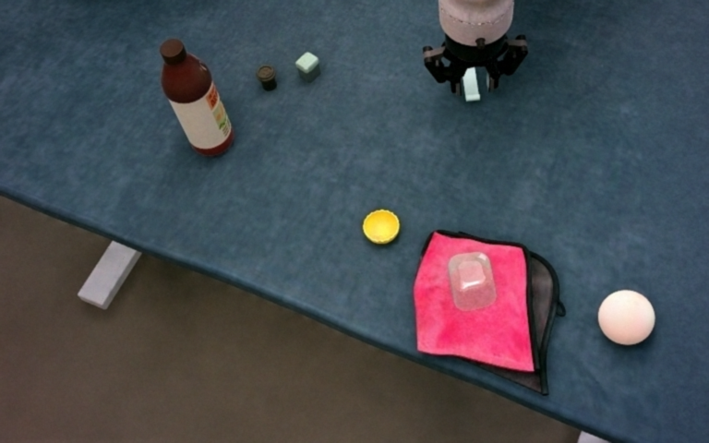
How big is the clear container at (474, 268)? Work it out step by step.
Real span ≈ 6.8 cm
Opposite edges: (466, 252), (476, 309)
Apparent span = sqrt((476 - 466)^2 + (309 - 252)^2) = 58 px
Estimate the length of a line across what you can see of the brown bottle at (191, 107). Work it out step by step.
Real span ≈ 6.1 cm
Opposite edges: (176, 114), (218, 96)
Apparent span = sqrt((218 - 176)^2 + (114 - 96)^2) = 46 px
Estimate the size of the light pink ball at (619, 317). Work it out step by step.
Real span ≈ 6.2 cm
Opposite edges: (598, 317), (654, 317)
Apparent span = 654 - 598 = 56 px
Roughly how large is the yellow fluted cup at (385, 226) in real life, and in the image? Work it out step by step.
Real span ≈ 4.6 cm
Opposite edges: (363, 226), (398, 226)
Apparent span = 398 - 363 = 35 px
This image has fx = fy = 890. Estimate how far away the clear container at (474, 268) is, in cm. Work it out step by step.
Depth = focal length * real span / apparent span = 890 * 6.8 / 58 = 104.3 cm
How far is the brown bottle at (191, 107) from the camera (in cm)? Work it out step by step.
Depth = focal length * real span / apparent span = 890 * 6.1 / 46 = 118.0 cm
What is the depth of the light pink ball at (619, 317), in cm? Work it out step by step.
Depth = focal length * real span / apparent span = 890 * 6.2 / 56 = 98.5 cm
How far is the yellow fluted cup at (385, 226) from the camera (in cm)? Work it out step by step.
Depth = focal length * real span / apparent span = 890 * 4.6 / 35 = 117.0 cm
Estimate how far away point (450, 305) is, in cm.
107.2
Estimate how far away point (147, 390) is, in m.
1.895
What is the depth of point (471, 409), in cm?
178.9
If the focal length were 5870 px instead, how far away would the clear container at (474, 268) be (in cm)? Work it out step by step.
Depth = focal length * real span / apparent span = 5870 * 6.8 / 58 = 688.2 cm
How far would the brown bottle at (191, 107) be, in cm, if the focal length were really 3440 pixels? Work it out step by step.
Depth = focal length * real span / apparent span = 3440 * 6.1 / 46 = 456.2 cm
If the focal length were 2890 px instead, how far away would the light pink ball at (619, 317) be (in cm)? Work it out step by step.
Depth = focal length * real span / apparent span = 2890 * 6.2 / 56 = 320.0 cm
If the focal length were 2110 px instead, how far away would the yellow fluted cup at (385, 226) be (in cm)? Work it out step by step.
Depth = focal length * real span / apparent span = 2110 * 4.6 / 35 = 277.3 cm
